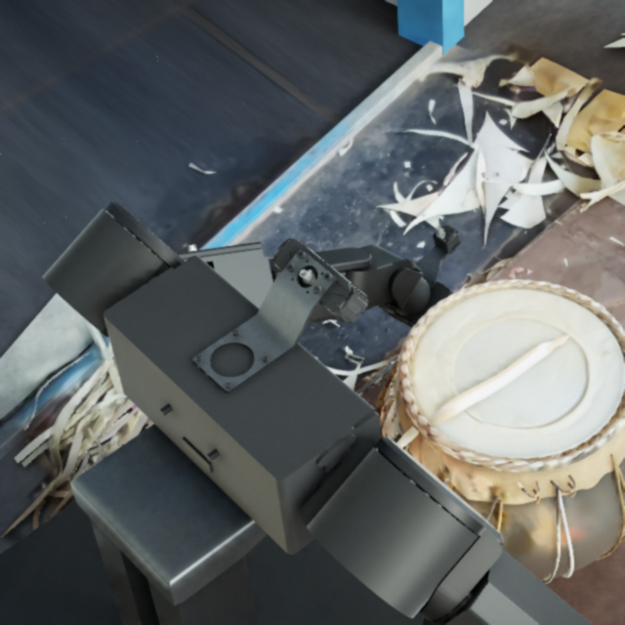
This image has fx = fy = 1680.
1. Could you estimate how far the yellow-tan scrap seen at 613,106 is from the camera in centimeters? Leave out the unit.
272
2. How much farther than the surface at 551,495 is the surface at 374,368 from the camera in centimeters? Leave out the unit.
50
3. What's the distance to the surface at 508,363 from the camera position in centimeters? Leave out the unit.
196
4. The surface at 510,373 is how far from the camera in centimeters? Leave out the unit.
195
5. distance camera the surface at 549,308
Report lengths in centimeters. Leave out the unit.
201
